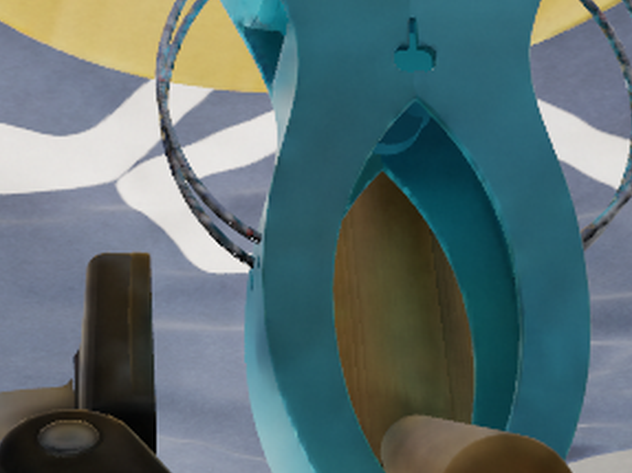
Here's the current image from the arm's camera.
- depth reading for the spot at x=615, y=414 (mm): 504
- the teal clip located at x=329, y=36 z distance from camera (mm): 164
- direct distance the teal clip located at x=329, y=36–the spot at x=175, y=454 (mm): 361
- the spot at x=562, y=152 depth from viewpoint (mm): 367
